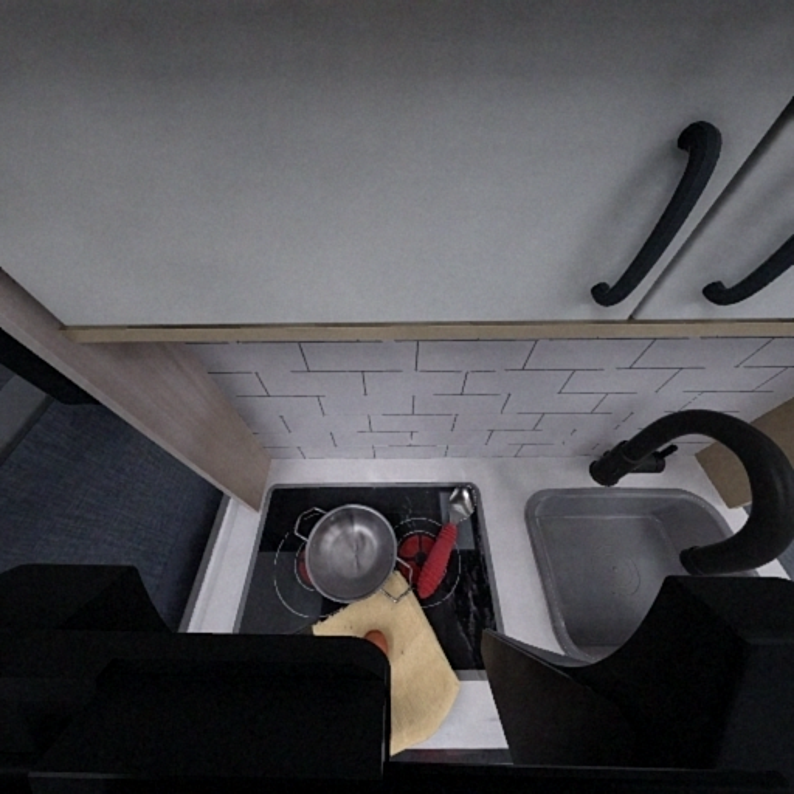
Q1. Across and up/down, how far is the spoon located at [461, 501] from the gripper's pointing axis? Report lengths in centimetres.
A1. right 7.9 cm / down 8.2 cm

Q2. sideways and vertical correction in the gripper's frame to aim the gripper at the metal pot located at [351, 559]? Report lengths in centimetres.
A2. left 5.5 cm / down 12.7 cm

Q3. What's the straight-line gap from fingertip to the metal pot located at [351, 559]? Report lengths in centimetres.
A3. approximately 24.2 cm

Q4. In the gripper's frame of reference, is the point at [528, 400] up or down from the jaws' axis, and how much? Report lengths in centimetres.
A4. up 5.7 cm

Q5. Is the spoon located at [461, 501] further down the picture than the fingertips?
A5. no

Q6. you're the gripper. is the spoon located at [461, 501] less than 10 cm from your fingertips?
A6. no

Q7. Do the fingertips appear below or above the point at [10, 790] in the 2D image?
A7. above

